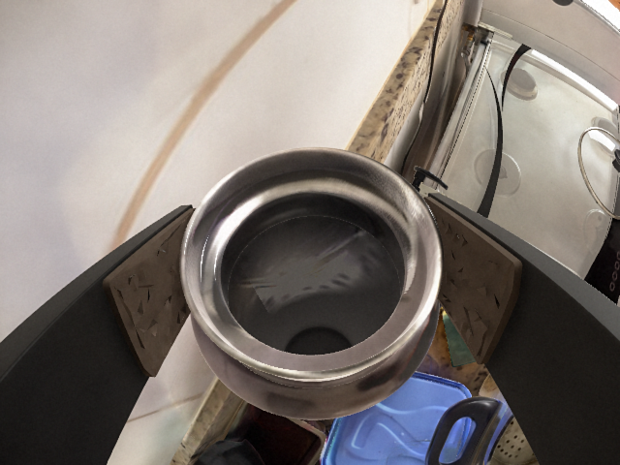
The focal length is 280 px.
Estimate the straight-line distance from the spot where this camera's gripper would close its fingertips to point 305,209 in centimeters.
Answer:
2.5

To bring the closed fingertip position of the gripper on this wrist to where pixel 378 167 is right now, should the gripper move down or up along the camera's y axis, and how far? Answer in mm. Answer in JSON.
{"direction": "up", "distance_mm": 22}

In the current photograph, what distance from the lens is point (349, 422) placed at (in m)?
0.25

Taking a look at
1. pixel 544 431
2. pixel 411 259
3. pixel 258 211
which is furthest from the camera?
pixel 258 211

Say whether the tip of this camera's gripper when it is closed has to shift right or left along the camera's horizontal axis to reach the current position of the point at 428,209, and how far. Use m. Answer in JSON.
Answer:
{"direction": "right", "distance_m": 0.031}

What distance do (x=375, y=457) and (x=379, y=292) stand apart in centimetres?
21.5

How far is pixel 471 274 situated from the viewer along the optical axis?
53 mm

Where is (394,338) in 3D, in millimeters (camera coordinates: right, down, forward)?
(20, 25, 61)

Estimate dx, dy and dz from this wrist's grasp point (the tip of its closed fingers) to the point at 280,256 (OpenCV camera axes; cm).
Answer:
(-1.6, 1.1, 6.4)

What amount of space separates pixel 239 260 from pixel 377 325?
0.10 m

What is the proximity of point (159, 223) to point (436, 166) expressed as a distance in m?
0.47

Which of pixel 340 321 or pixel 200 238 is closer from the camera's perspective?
pixel 200 238

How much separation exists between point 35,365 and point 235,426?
377mm

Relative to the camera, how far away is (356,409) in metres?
0.07

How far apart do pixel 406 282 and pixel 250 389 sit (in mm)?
54

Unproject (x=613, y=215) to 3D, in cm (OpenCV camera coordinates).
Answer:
(56.8, -3.2, 29.8)

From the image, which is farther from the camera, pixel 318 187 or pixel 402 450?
pixel 402 450

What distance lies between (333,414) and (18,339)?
0.08 metres

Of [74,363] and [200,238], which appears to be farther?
[200,238]

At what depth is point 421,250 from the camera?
7.4 cm

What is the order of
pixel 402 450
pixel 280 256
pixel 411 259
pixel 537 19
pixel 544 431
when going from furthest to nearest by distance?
pixel 537 19 → pixel 402 450 → pixel 280 256 → pixel 411 259 → pixel 544 431

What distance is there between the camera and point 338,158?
0.281 feet

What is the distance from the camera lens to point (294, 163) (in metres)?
0.09

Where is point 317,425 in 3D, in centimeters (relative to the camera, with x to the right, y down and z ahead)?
(0.9, 25.0, 30.2)

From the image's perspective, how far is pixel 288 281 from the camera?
0.18 meters

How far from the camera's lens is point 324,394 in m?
0.07

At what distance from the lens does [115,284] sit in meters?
0.04
